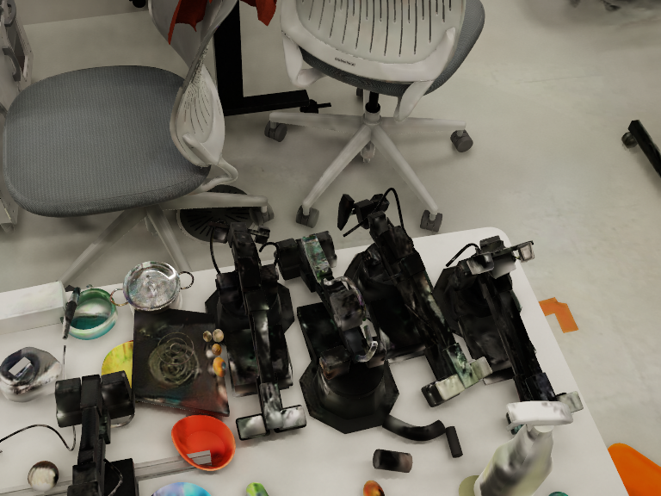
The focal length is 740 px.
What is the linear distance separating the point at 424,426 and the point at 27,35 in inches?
89.95

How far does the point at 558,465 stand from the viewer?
47.09 inches

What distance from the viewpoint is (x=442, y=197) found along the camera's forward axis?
7.825 ft

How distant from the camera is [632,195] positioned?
243.3 centimetres

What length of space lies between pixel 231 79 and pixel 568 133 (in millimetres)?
1172

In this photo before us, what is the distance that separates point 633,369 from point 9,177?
1.685 m

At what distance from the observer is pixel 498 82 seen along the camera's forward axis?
2.735 meters

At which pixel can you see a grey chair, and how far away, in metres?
[410, 61], 1.835 metres

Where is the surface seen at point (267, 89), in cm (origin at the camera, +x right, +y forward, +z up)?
(-22.5, 264.7, 56.1)

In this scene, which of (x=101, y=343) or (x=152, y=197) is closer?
(x=101, y=343)

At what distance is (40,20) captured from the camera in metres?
2.817

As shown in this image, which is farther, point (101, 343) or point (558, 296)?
point (558, 296)

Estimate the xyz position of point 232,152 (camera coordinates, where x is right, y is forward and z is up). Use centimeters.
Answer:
(-32.2, 245.6, 31.4)

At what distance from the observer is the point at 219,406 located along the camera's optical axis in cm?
117.9

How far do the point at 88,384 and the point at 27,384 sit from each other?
5.54 inches

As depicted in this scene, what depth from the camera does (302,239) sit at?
1297 millimetres

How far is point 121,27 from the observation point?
2.813m

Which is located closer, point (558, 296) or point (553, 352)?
point (553, 352)
